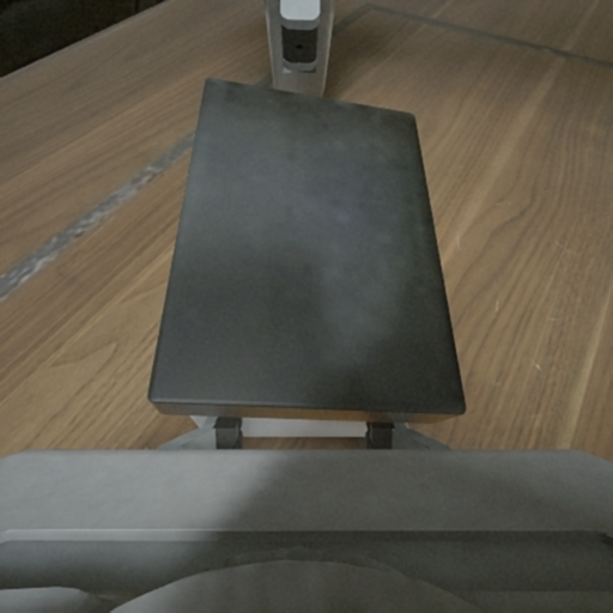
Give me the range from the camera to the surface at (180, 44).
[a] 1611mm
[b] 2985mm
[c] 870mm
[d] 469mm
d
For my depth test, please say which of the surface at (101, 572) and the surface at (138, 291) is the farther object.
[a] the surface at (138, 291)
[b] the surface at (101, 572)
a
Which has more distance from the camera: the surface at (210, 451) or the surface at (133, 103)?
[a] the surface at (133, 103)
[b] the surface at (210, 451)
a
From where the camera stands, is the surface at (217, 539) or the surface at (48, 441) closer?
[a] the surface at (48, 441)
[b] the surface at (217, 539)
b
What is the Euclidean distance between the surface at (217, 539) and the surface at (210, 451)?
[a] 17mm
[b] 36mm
b
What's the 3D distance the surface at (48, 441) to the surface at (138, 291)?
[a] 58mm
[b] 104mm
b
